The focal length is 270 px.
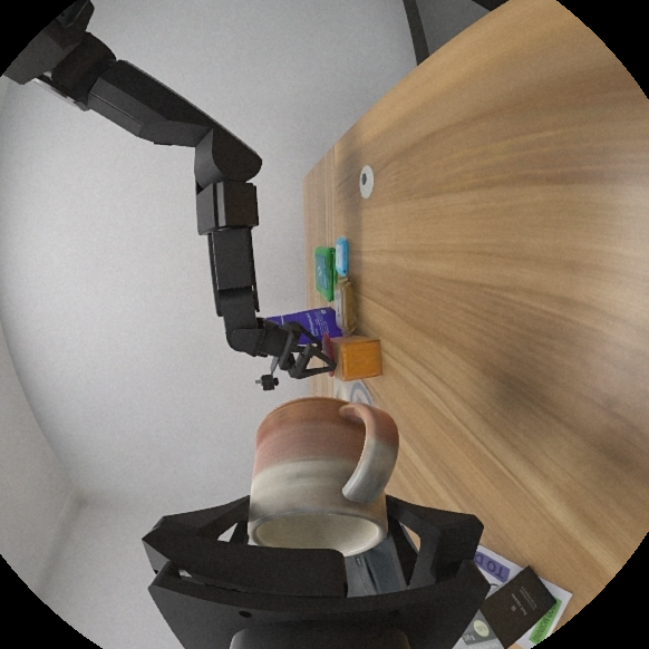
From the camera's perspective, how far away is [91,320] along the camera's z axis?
1.00 meters

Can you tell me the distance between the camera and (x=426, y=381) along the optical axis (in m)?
0.36

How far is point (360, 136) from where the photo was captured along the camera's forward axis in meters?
0.45

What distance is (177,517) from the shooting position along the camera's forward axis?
78 mm

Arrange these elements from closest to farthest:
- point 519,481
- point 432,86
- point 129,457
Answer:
1. point 519,481
2. point 432,86
3. point 129,457

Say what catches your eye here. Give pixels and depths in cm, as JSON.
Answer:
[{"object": "orange box", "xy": [355, 362], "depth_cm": 48.4}]

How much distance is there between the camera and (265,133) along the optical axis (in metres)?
0.97

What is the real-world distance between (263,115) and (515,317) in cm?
124.9

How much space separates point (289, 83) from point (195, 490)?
2388 mm

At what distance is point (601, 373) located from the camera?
119mm

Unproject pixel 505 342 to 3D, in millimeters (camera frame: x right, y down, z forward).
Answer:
(170, 18, 217)

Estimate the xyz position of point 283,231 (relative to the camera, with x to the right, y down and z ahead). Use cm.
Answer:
(-17.6, -40.4, 112.8)

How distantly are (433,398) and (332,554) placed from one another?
31.3 cm

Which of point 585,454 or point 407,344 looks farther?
point 407,344

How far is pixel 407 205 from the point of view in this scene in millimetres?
352

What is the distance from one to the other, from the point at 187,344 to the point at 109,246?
1.964ft

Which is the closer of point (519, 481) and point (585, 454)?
point (585, 454)

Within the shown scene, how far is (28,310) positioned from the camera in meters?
0.85
